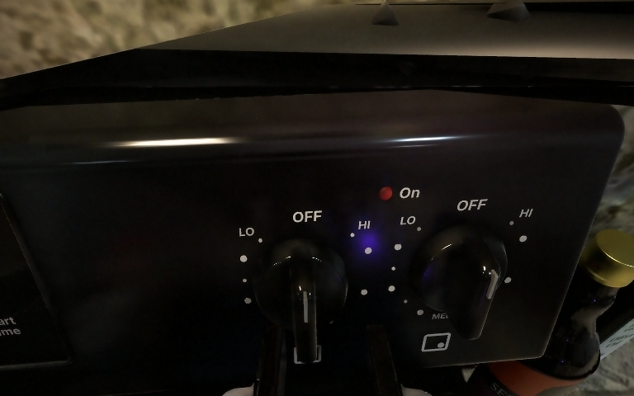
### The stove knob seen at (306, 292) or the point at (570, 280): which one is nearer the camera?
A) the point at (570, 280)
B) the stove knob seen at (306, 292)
B)

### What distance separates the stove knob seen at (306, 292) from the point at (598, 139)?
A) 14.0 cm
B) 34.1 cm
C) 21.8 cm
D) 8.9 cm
A)

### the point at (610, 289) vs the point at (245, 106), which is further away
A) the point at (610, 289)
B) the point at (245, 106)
A)

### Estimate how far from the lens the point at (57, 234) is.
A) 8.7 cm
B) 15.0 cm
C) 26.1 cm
B)

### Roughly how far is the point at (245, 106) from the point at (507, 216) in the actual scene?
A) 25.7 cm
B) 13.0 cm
B)

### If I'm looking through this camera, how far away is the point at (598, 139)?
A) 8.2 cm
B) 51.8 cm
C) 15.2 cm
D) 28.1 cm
C)

